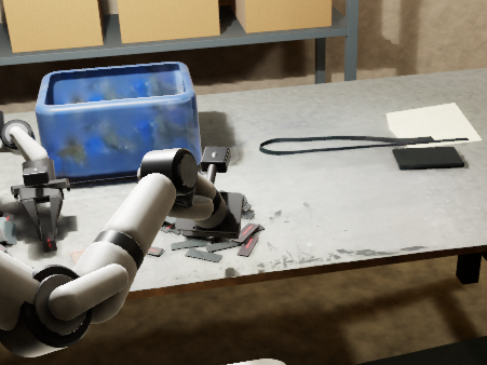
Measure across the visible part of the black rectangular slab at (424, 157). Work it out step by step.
Physical size ≈ 14.3 cm
Edges: (394, 159), (460, 156)
Apparent size = sqrt((460 - 394)^2 + (159 - 156)^2) = 66 px
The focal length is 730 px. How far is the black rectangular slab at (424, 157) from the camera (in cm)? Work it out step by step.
Depth = focal length * physical size / apparent size = 730 * 14.3 / 66 = 158.2 cm
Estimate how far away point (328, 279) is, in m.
2.406
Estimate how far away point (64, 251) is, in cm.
131.0
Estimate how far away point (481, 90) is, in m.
1.953
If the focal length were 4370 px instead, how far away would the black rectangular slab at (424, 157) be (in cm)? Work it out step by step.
Depth = focal length * physical size / apparent size = 4370 * 14.3 / 66 = 946.8 cm
